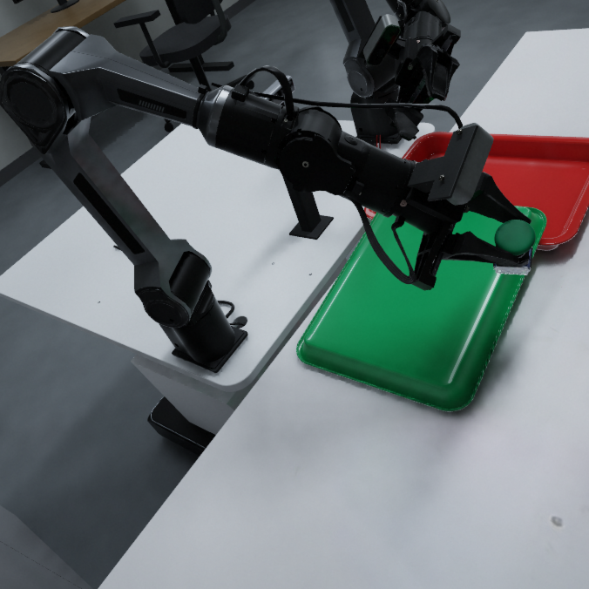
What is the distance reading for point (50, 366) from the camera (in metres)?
2.094

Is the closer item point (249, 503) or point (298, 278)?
point (249, 503)

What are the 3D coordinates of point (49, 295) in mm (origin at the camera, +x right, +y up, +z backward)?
(-473, -3, -1041)

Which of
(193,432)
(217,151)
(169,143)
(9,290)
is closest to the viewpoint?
(9,290)

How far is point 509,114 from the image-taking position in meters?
1.007

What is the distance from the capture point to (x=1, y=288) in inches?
43.92

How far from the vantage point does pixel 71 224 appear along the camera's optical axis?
4.035 feet

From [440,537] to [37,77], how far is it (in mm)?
559

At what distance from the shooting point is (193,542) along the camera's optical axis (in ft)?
1.919

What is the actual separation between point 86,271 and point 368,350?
0.651m

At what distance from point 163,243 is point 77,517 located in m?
1.231

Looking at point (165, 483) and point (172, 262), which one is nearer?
point (172, 262)

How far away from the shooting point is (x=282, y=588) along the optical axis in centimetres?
52.2

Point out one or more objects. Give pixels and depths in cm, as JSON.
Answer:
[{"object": "green button", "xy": [515, 230], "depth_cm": 52.8}]

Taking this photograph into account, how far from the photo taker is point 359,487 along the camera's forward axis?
57.3cm

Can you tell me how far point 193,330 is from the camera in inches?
28.42

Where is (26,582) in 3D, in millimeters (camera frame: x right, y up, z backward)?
(-447, -481, -887)

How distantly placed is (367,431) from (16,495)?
4.959ft
